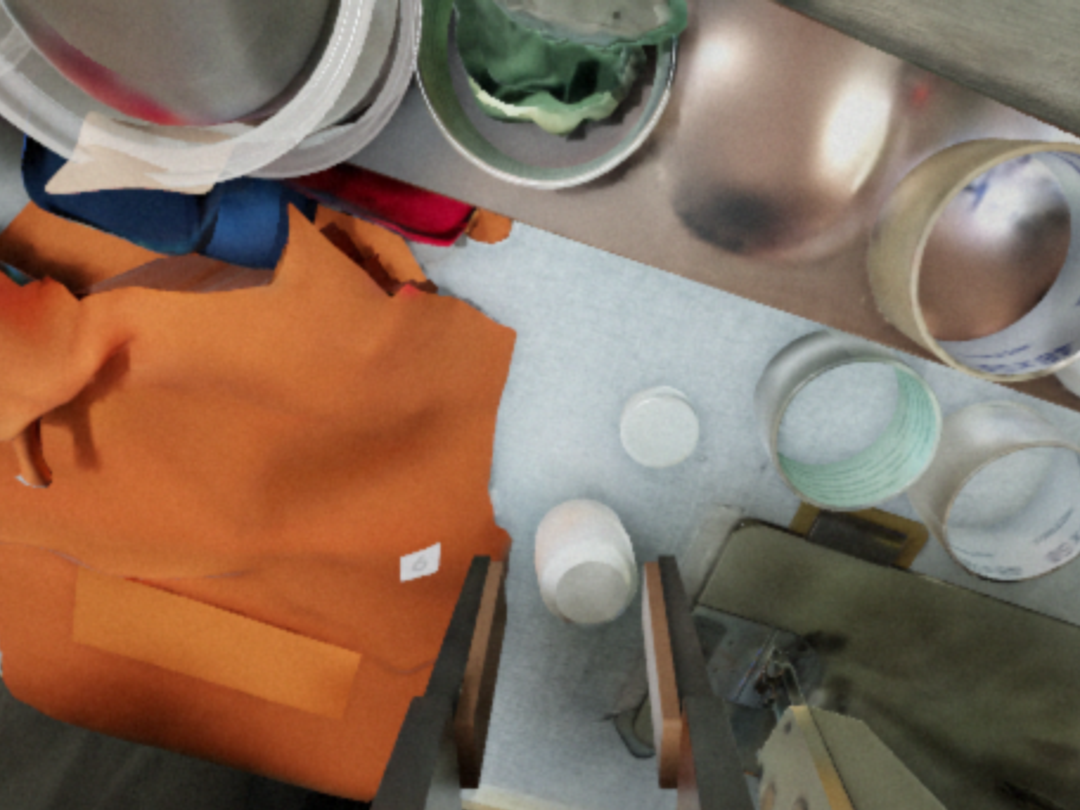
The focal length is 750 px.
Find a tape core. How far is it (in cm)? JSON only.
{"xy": [875, 474], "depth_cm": 38.6}
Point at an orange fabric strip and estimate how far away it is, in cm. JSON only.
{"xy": [320, 688], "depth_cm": 46.0}
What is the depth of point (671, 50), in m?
0.23
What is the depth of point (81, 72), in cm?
18.0
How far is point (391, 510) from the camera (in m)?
0.40
